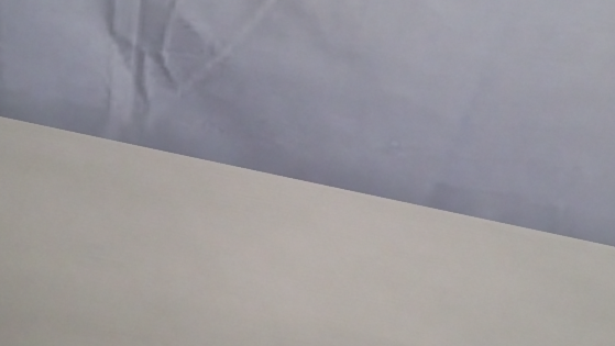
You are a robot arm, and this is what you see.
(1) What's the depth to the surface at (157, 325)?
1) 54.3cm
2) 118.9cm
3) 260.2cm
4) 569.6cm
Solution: 1
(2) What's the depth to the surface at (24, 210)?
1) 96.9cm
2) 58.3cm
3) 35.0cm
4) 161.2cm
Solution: 2
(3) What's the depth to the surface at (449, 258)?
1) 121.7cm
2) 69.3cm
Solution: 2
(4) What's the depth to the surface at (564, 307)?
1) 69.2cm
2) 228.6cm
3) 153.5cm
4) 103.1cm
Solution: 1
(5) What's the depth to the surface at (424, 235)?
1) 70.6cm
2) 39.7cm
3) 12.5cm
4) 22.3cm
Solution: 1
